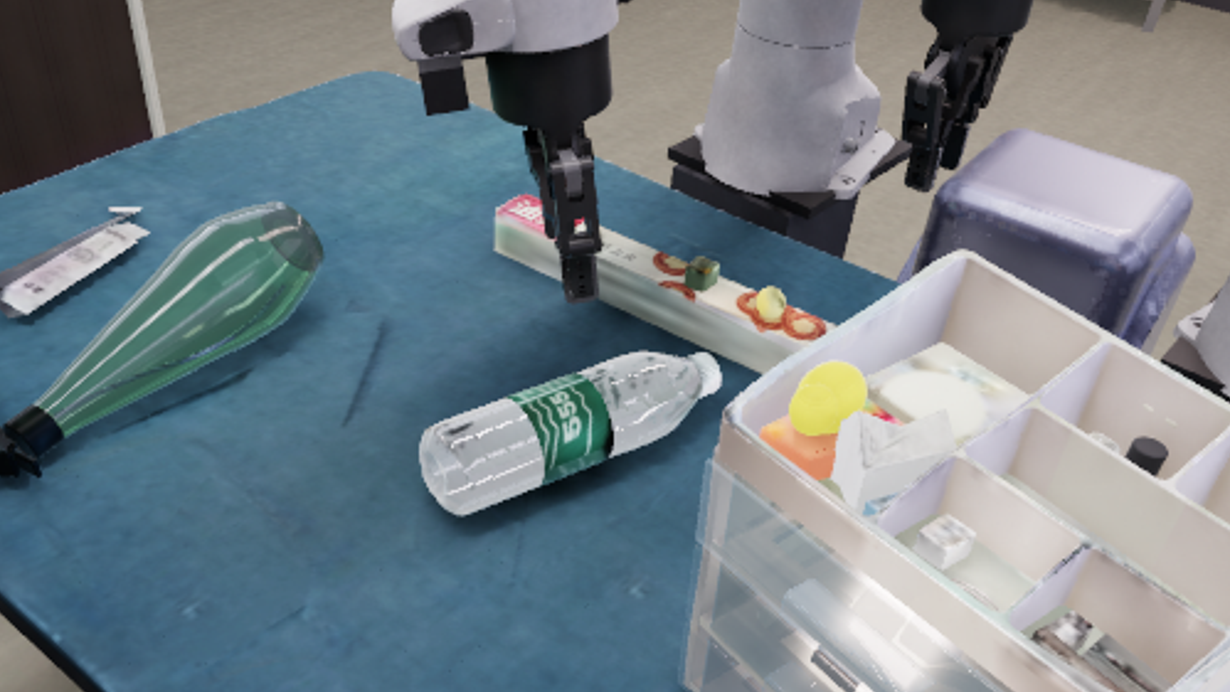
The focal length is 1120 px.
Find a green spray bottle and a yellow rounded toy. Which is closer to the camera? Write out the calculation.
Green spray bottle: at (205, 286), depth ≈ 78.3 cm
Yellow rounded toy: at (817, 414), depth ≈ 47.2 cm
Compare the depths: 47.2 < 78.3
Closer to the camera: yellow rounded toy
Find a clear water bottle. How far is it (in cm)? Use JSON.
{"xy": [476, 459], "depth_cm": 68.8}
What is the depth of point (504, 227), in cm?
95.7
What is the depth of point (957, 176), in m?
1.094
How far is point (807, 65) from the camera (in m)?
1.014
